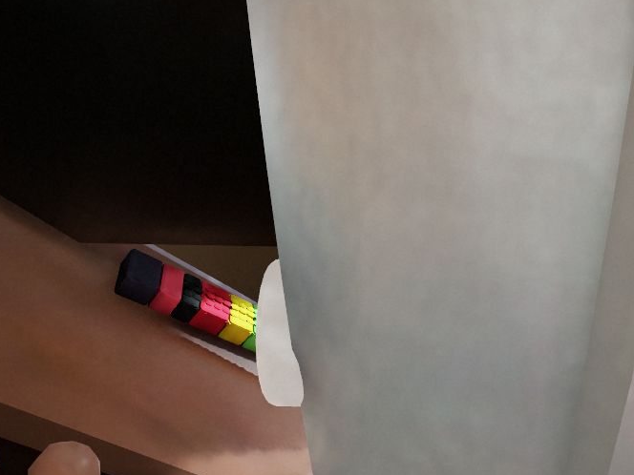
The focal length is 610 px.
Question: Need the camera-distance difference: the multicoloured striped block seen at column 137, row 287 minus the spot at column 303, row 49. Round it.
Answer: 20 cm

Question: So how far away from us is the spot at column 535, row 435 in this picture? Round it.
Answer: 5 cm

Question: If you measured straight from the spot at column 398, row 172 to the spot at column 538, row 253 with a ruler, what would you get? Round it.
Answer: 1 cm

Question: What is the distance between the camera and the spot at column 538, row 253? Round it.
Answer: 4 cm

Question: Which is the far one, the spot at column 398, row 172 or the spot at column 241, row 316?
Answer: The spot at column 241, row 316

